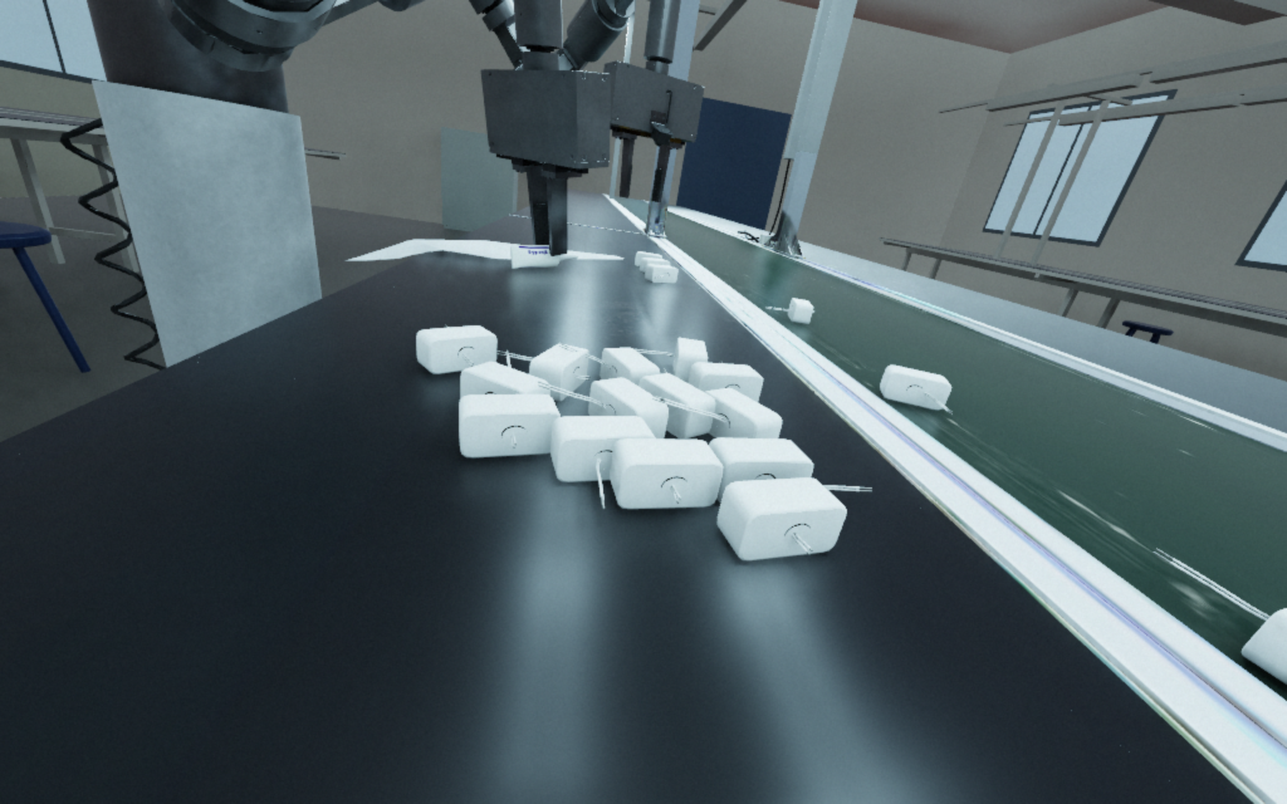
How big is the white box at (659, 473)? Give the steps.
Physical span ≈ 4.2 cm
Opposite edges: (609, 473), (722, 473)
Span in pixels = 722 − 609 = 113 px
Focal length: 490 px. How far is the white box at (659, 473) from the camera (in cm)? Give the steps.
Distance = focal length × physical span / span in pixels = 490 × 4.2 / 113 = 18.2 cm
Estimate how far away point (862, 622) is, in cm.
14.5
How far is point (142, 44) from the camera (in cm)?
42.4
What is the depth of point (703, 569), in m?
0.156
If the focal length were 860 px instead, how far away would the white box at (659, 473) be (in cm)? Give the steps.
Distance = focal length × physical span / span in pixels = 860 × 4.2 / 113 = 32.0 cm
